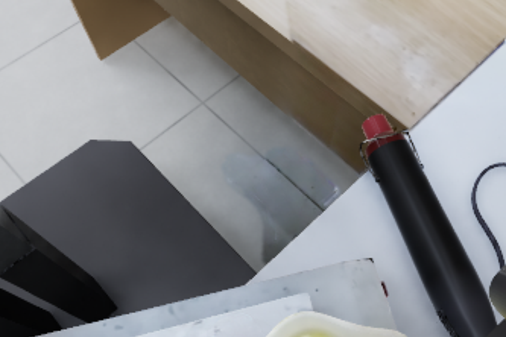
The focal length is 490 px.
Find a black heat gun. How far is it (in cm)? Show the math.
Position in the image: (403, 201)
Edges: (404, 243), (449, 221)
Apparent span = √((449 − 404)² + (243 − 221)²) = 50 px
Physical span ≈ 4.2 cm
Depth = focal length × physical span ÷ apparent span = 490 × 4.2 ÷ 50 = 41.2 cm
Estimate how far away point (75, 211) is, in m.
0.99
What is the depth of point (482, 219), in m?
0.45
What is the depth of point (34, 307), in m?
0.82
